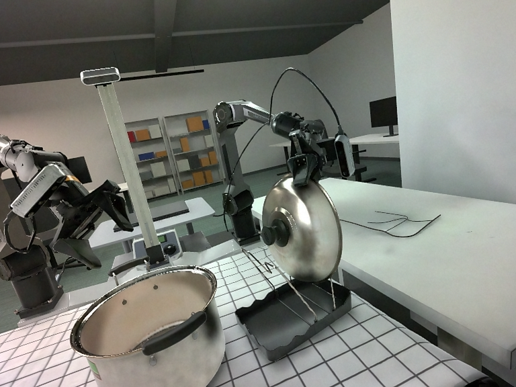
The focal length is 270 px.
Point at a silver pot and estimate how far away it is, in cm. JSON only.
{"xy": [166, 324], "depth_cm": 56.3}
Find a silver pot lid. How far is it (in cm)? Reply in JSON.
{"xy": [302, 243], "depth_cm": 45.6}
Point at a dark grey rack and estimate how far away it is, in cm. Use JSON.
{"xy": [280, 328], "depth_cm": 50.0}
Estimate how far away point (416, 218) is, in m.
0.861
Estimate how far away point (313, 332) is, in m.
0.468
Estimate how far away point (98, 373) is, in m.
0.366
